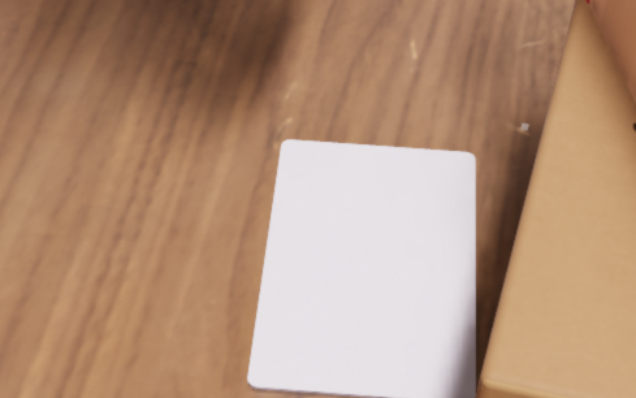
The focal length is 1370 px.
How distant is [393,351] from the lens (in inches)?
13.09

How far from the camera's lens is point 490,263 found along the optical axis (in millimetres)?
357

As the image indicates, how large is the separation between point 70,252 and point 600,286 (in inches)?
6.62

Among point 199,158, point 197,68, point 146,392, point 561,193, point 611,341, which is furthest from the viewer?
point 197,68

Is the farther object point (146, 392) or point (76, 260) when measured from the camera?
point (76, 260)

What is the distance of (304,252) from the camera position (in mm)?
355

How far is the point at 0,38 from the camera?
418 millimetres

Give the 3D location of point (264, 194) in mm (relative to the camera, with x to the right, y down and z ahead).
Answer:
(-14, -1, 373)

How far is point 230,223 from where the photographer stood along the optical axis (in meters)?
0.365

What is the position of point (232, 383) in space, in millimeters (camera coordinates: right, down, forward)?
(-20, 44, 327)

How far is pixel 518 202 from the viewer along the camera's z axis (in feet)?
1.224

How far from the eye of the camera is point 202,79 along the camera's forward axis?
0.407 m

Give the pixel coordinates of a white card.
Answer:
[380,308]

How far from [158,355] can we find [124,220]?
47mm

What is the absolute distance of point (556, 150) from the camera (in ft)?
0.836

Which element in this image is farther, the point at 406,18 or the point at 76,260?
the point at 406,18

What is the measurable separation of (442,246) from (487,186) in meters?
0.029

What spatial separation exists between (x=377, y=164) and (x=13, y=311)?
106 mm
